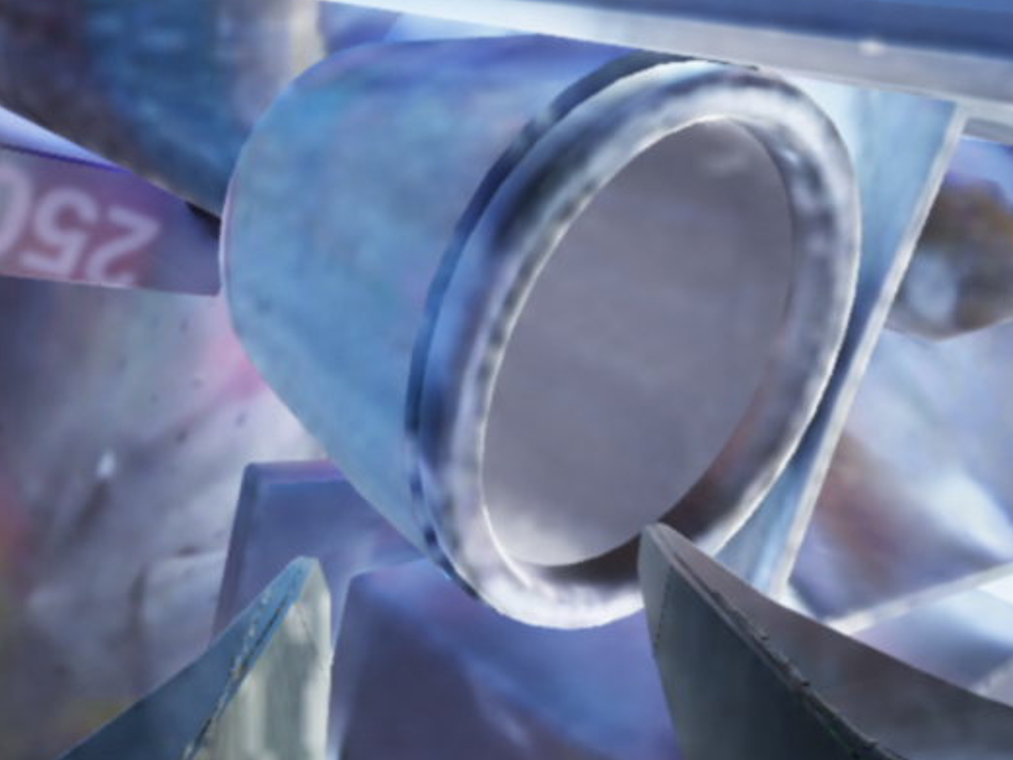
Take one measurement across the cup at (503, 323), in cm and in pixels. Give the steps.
Actual span ~ 13.9 cm
Edge pixels: (221, 280), (829, 374)
Span in the image = sqrt((829 - 221)**2 + (374 - 280)**2) = 615 px
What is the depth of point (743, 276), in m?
0.236
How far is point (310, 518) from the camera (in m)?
0.295
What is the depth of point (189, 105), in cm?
31.8
